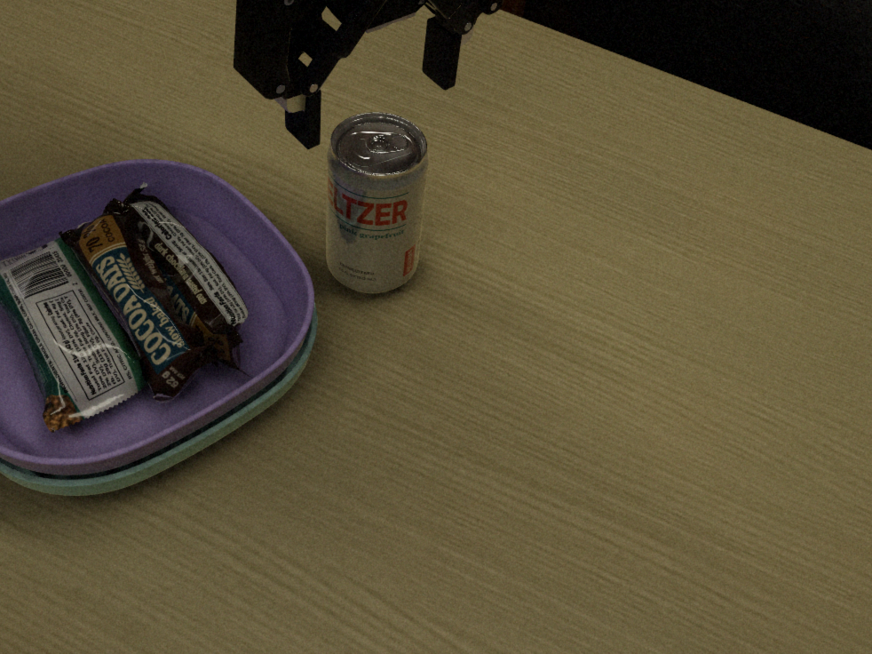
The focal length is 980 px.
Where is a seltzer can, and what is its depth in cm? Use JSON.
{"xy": [360, 185], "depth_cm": 53.6}
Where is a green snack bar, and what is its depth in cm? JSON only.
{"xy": [62, 326], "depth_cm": 49.7}
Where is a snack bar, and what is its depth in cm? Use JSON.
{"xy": [156, 324], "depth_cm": 49.9}
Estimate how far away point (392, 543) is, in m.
0.50
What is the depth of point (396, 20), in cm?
48.4
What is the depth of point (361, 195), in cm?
54.0
